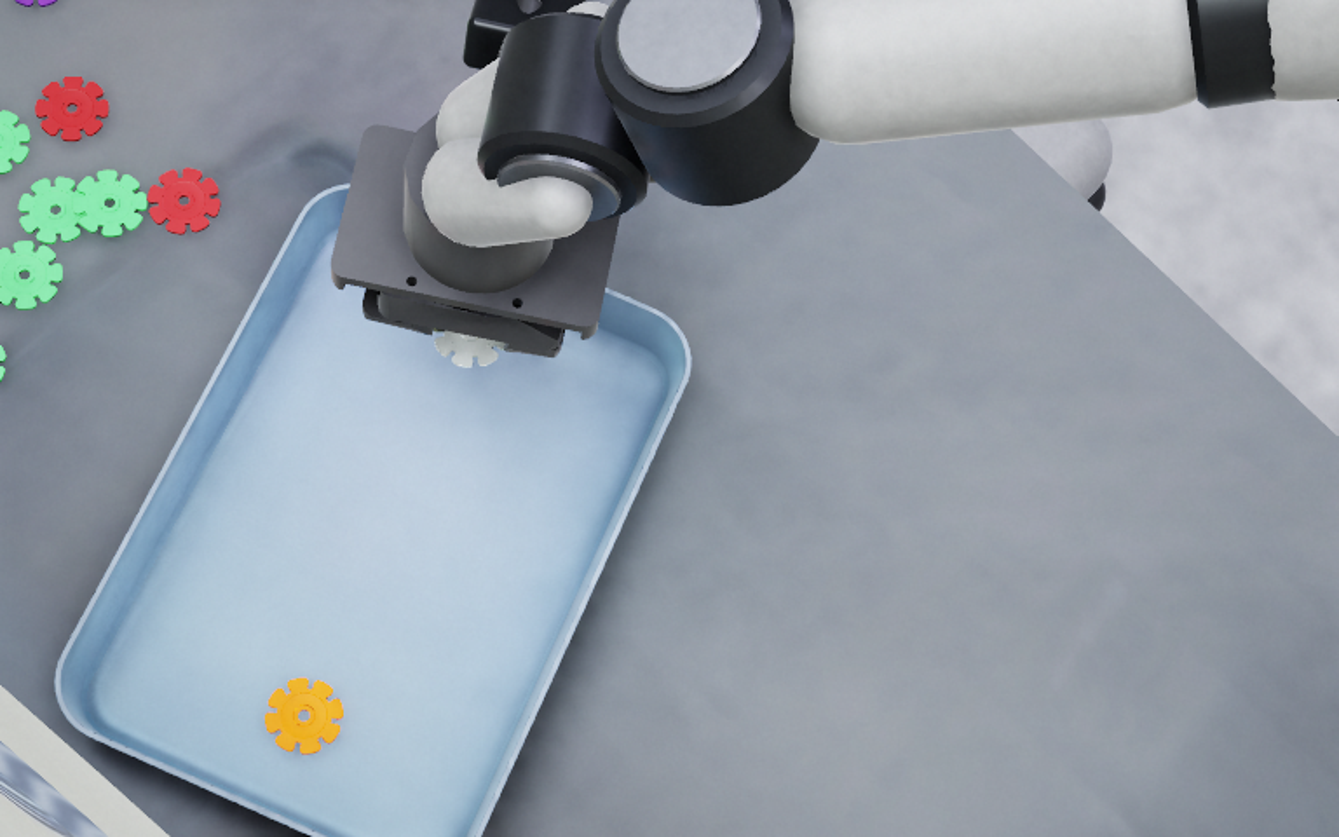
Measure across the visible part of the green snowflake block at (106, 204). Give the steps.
Actual size ≈ 3.2 cm
Edge pixels: (71, 204), (146, 204)
Size in the image = 146 - 71 = 75 px
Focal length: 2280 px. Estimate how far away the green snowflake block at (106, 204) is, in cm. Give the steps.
Depth = focal length × actual size / size in the image = 2280 × 3.2 / 75 = 97.3 cm
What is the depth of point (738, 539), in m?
1.001
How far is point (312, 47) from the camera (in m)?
1.059
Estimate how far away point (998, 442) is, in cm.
103.0
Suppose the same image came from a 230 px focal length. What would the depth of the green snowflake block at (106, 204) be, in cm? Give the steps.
Depth = focal length × actual size / size in the image = 230 × 3.2 / 75 = 9.8 cm
